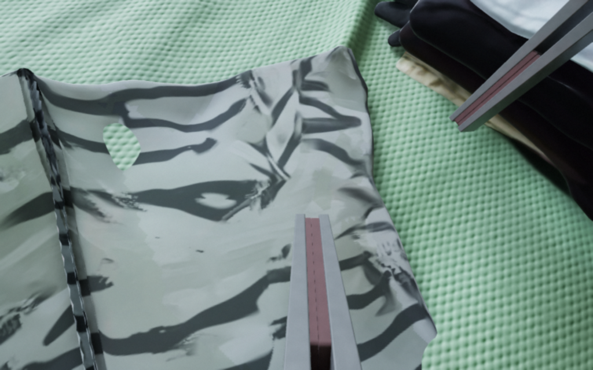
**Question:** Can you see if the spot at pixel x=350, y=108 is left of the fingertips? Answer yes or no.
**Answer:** No.

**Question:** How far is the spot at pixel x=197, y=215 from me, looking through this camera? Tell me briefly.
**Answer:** 242 millimeters.

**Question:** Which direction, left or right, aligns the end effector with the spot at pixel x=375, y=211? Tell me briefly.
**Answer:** Confirmed: right.

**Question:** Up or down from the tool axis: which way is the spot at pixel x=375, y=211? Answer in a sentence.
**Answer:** It's down in the gripper's frame.

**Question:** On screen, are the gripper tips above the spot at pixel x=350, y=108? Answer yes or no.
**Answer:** No.

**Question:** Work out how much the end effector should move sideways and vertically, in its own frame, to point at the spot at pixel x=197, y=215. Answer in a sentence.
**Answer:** The gripper should go 72 millimeters left and 51 millimeters down.

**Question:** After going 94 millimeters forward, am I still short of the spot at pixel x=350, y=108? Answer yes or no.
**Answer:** Yes.

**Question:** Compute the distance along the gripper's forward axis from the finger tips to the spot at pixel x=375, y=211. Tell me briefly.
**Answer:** Still 104 millimeters.

